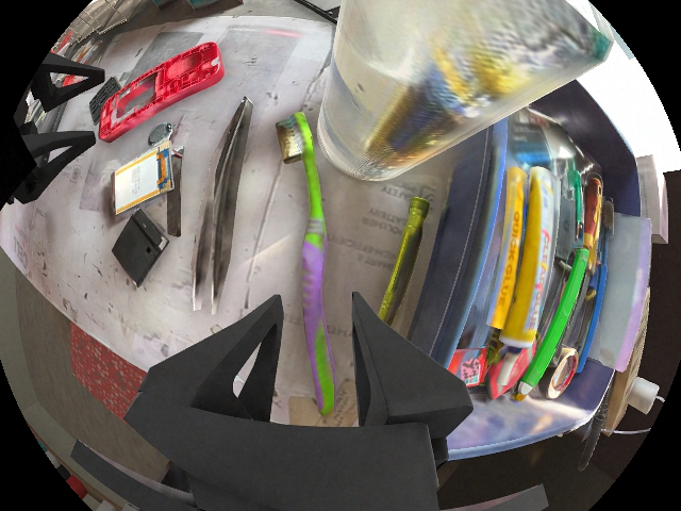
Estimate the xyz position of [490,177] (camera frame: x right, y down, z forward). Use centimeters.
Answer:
(6.5, -3.4, 8.9)

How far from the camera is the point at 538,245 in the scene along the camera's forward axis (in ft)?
0.402

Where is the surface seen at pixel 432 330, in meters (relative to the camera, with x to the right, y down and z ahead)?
(0.047, 0.039, 0.116)

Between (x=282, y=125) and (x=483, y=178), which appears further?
(x=282, y=125)

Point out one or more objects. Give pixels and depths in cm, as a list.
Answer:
- steel tweezers [222, 201]: 13.3 cm
- toothbrush [318, 348]: 13.6 cm

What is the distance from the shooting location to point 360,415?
0.082m

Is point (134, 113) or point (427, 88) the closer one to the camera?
point (427, 88)

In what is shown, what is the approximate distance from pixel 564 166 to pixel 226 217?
0.285 m

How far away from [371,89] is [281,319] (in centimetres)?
10.6

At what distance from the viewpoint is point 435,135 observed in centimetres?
7.4

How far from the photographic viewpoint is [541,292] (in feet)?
0.403

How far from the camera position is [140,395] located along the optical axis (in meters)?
0.038

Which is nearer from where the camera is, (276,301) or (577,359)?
(276,301)

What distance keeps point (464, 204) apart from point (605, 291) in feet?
0.733

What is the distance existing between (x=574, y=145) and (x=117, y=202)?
415mm

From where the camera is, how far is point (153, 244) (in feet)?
0.433

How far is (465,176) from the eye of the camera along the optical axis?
0.124m

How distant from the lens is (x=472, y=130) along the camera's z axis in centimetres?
6.8
